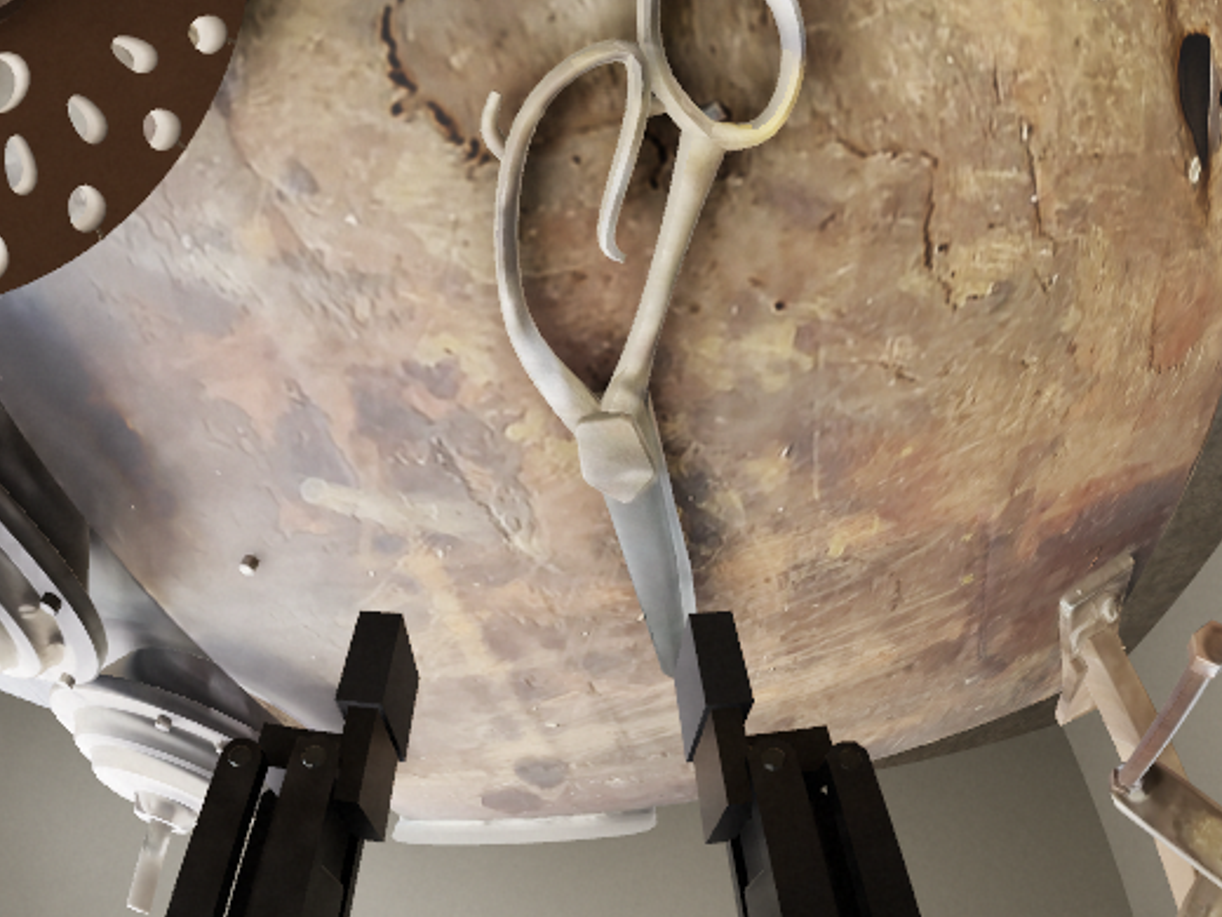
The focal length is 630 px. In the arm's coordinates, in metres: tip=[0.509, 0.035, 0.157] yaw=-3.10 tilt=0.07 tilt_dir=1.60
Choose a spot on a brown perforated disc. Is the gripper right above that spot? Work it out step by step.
Brown perforated disc: pixel (62, 43)
Going straight down, the gripper lands at: (551, 333)
Gap right in the picture ≈ -0.098 m
Gap up in the picture ≈ 0.098 m
Picture right, in the arm's axes = (cos(yaw), sin(yaw)) = (cos(-3.10), sin(-3.10)) = (-0.999, -0.042)
Picture up, in the arm's axes = (-sin(yaw), cos(yaw)) = (0.042, -0.999)
Move = gap right × picture right + gap up × picture up = -0.098 × (-0.999, -0.042) + 0.098 × (0.042, -0.999) = (0.102, -0.094) m
New position = tip + move = (0.509, 0.035) + (0.102, -0.094) = (0.611, -0.059) m
Length of the move = √(0.102² + (-0.094)²) = 0.139 m
Lined up (within 0.02 m)? 0.139 ≥ 0.02, so no
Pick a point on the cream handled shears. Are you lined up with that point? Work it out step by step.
Cream handled shears: pixel (661, 572)
Going straight down, the gripper lands at: (551, 333)
Gap right in the picture ≈ 0.039 m
Gap up in the picture ≈ -0.087 m
Picture right, in the arm's axes = (cos(yaw), sin(yaw)) = (cos(-3.10), sin(-3.10)) = (-0.999, -0.042)
Picture up, in the arm's axes = (-sin(yaw), cos(yaw)) = (0.042, -0.999)
Move = gap right × picture right + gap up × picture up = 0.039 × (-0.999, -0.042) + (-0.087) × (0.042, -0.999) = (-0.043, 0.085) m
New position = tip + move = (0.509, 0.035) + (-0.043, 0.085) = (0.466, 0.120) m
Length of the move = √((-0.043)² + 0.085²) = 0.095 m
Lined up (within 0.02 m)? 0.095 ≥ 0.02, so no
